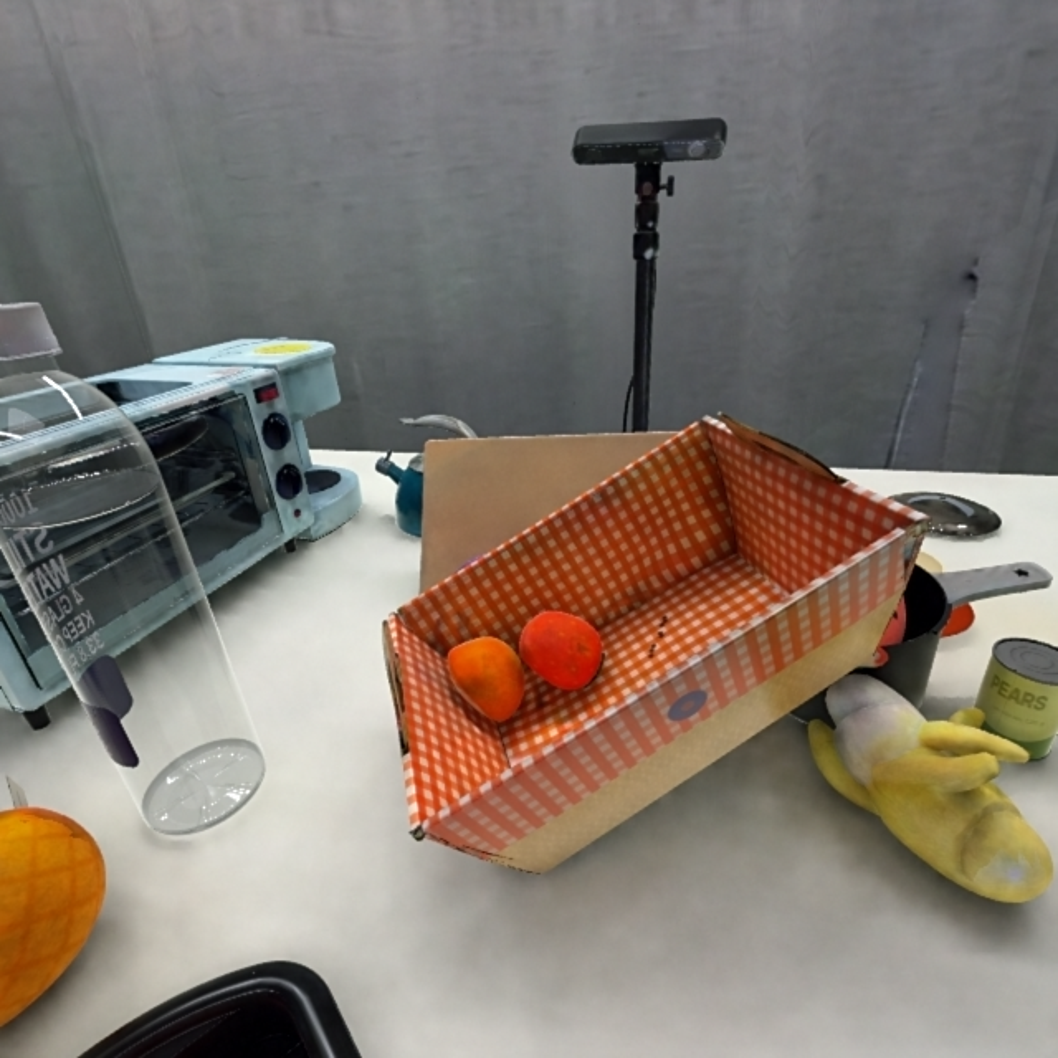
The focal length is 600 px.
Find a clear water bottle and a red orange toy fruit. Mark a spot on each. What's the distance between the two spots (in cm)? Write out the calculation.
Clear water bottle: at (101, 490), depth ≈ 27.1 cm
Red orange toy fruit: at (561, 640), depth ≈ 37.9 cm
Difference across the image ≈ 23.1 cm
Depth difference = 37.9 − 27.1 = 10.8 cm
Straight-line distance = √(difference across the image² + depth difference²) = √(23.1² + 10.8²) = 25.5 cm
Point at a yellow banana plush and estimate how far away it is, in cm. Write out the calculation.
Location: (880, 772)
Edge pixels: (897, 837), (983, 730)
Apparent size = √((983 − 897)² + (837 − 730)²) = 137 px
True size ≈ 7.0 cm
Depth = focal length × true size ÷ apparent size = 600 × 7.0 ÷ 137 = 30.7 cm
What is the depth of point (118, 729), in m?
0.315
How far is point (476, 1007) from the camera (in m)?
0.270
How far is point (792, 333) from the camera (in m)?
1.188
